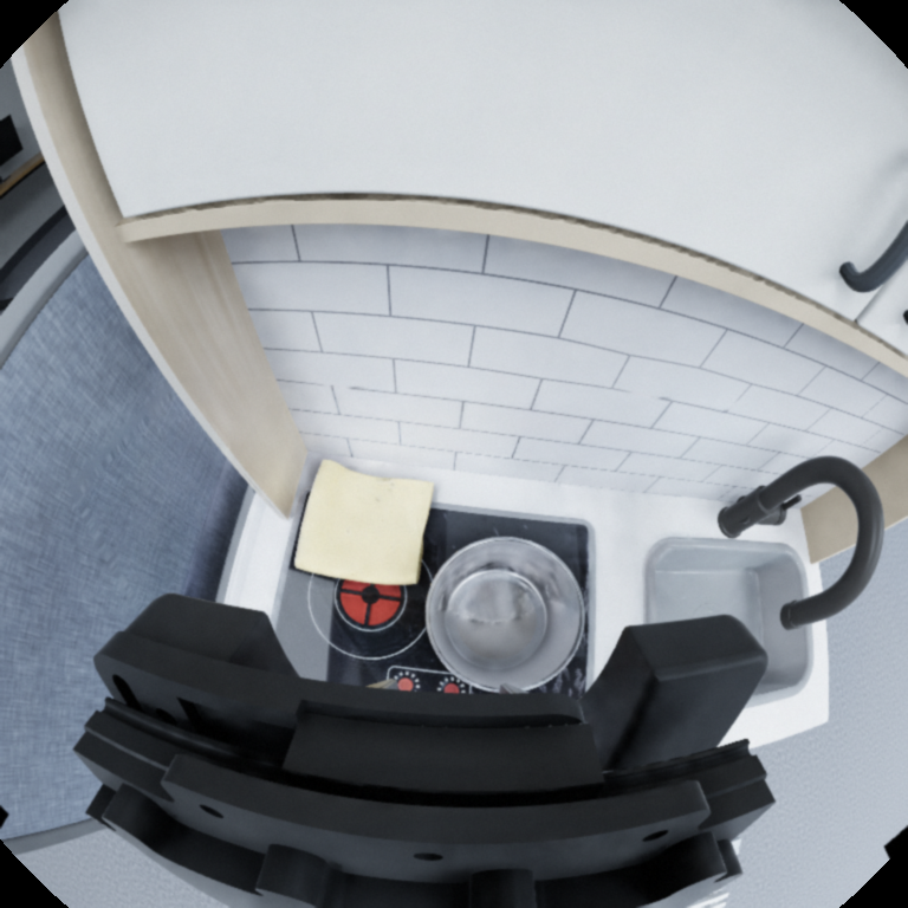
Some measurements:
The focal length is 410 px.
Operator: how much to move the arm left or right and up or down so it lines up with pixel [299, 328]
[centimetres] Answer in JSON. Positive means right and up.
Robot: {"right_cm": -10.0, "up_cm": 13.5}
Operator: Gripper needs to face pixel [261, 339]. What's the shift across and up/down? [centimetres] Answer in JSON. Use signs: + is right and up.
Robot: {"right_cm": -13.3, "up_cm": 12.9}
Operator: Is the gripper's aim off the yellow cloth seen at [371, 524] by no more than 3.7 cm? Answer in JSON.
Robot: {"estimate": false}
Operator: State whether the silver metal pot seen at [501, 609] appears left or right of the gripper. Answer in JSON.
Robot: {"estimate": "right"}
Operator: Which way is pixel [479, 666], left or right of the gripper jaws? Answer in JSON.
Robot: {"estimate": "right"}
